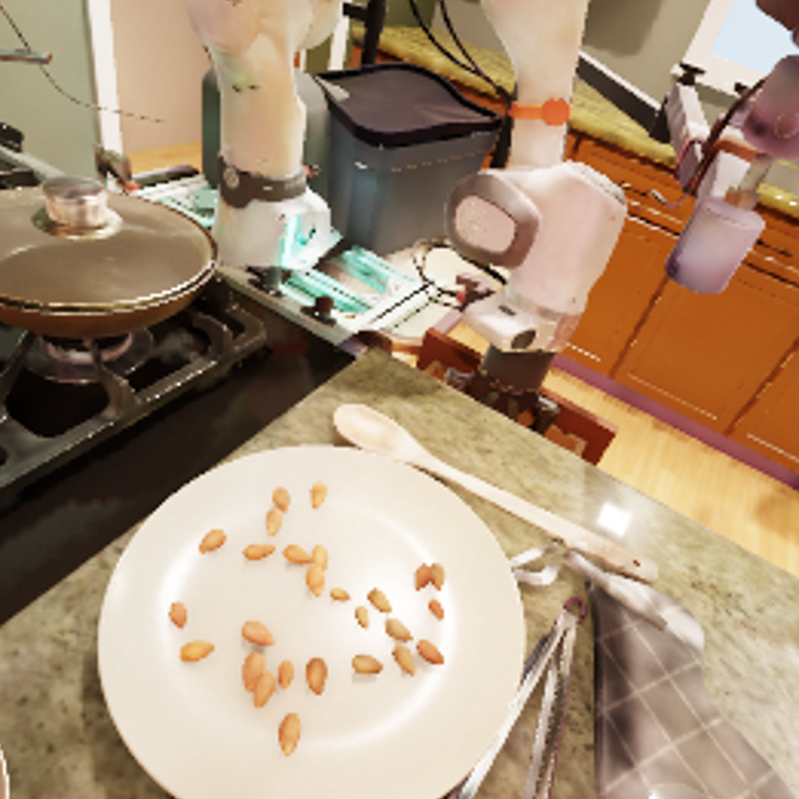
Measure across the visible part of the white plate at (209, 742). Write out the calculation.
Actual span ≈ 25.2 cm
Edges: (98, 639), (526, 639)
Span in the image = 526 − 98 = 428 px
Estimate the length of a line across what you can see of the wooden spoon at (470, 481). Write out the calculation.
Actual span ≈ 30.1 cm
Edges: (334, 413), (657, 575)
Span in the image = √((657 − 334)² + (575 − 413)²) = 361 px
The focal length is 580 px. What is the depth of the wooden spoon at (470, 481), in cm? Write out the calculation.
Depth = focal length × actual span ÷ span in the image = 580 × 30.1 ÷ 361 = 48.4 cm
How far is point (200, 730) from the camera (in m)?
0.304
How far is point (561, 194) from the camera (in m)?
0.555
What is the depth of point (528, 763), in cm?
34.4
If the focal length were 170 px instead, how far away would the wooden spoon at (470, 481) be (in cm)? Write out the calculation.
Depth = focal length × actual span ÷ span in the image = 170 × 30.1 ÷ 361 = 14.2 cm
